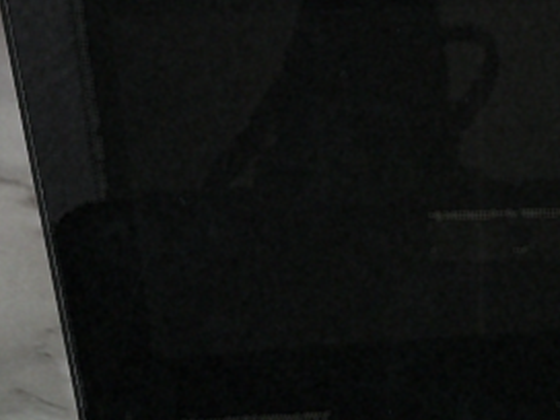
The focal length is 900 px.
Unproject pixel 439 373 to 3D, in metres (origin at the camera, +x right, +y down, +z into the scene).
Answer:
(0.018, 0.018, 0.100)

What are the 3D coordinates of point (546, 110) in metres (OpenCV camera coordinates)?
(0.026, -0.010, 0.086)

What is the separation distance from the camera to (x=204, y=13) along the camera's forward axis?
8.6 centimetres

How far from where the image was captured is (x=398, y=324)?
98 mm

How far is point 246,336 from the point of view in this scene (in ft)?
0.330

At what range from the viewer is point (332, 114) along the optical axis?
0.291 feet

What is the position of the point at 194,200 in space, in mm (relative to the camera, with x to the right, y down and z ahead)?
(-8, -1, 94)

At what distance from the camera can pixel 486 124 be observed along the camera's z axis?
0.087 m

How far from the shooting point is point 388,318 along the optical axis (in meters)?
0.098

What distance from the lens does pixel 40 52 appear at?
0.089 metres

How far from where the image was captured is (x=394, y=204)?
0.302ft

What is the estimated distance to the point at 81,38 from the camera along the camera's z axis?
0.088 meters
